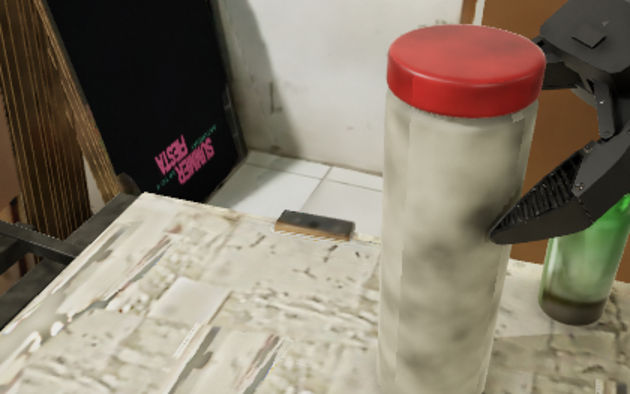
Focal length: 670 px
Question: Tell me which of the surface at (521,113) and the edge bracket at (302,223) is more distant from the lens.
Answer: edge bracket at (302,223)

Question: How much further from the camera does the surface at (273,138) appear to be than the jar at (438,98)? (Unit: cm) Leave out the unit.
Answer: 188.3

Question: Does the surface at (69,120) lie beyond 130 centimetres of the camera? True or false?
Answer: true

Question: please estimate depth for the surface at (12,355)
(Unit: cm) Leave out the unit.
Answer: 55.9

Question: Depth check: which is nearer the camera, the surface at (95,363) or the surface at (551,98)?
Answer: surface at (95,363)

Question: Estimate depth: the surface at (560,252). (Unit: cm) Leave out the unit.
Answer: 53.9

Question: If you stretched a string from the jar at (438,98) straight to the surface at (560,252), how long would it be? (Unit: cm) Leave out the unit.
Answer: 25.2

